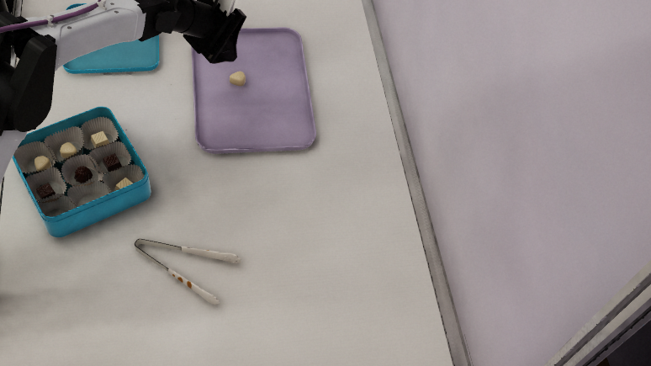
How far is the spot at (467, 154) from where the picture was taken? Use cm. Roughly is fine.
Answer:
112 cm
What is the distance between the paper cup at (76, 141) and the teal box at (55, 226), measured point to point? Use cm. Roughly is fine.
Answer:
20 cm
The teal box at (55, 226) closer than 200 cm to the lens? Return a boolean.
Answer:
True
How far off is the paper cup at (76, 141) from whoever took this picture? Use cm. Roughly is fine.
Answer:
129 cm
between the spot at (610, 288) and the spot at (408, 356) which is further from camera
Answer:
The spot at (408, 356)
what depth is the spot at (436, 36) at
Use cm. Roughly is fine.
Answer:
123 cm
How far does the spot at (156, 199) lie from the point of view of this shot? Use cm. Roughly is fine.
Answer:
125 cm
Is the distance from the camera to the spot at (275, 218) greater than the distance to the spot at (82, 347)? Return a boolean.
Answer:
True
